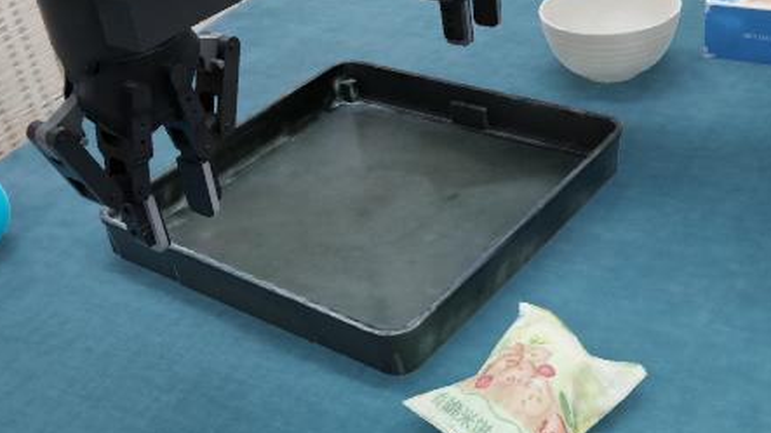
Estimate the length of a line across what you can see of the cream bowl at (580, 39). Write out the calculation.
Physical size ≈ 10.6 cm
Edge pixels: (544, 31), (675, 31)
Size in pixels = 675 - 544 = 131 px
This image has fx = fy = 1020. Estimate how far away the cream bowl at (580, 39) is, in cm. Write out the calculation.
Depth = focal length × physical size / size in pixels = 1020 × 10.6 / 131 = 82.5 cm
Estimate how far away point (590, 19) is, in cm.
92.0
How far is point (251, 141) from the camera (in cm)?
83.0
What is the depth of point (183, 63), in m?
0.567
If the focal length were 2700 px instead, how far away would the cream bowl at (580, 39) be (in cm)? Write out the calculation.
Depth = focal length × physical size / size in pixels = 2700 × 10.6 / 131 = 218.5 cm
